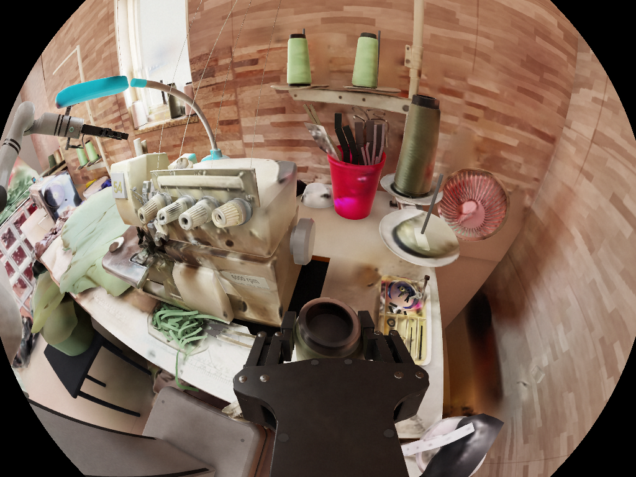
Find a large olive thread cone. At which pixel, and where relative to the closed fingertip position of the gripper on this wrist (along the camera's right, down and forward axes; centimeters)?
[421, 162], offset (16.1, -18.3, 18.0)

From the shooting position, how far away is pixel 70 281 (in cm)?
30.5

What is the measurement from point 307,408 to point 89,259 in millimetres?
582

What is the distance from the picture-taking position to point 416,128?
0.30 m

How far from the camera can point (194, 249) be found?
254 mm

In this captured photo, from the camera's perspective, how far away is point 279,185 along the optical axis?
0.22 metres

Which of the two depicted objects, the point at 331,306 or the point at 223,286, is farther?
the point at 223,286

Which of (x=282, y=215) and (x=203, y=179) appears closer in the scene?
(x=203, y=179)

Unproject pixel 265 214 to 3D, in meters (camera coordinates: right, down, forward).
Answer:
(-0.051, -0.023, 0.217)

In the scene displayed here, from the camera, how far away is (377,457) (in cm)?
4.8

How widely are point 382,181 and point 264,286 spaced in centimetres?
28.7

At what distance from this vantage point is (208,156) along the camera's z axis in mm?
310

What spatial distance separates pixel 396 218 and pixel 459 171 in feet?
0.64

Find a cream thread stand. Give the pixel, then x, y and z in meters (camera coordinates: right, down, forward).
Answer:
(414, 239), at (0.132, 0.001, 0.295)

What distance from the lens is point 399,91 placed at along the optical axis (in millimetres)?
353

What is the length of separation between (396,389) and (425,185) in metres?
0.35

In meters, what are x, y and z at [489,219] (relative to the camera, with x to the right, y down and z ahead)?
(0.344, -0.038, 0.371)

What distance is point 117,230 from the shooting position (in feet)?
1.40

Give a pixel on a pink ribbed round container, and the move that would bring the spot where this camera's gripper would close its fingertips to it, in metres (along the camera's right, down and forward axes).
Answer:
[489,200], offset (0.346, -0.137, 0.225)

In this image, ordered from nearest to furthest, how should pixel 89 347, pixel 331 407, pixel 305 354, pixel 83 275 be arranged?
pixel 331 407 < pixel 305 354 < pixel 83 275 < pixel 89 347
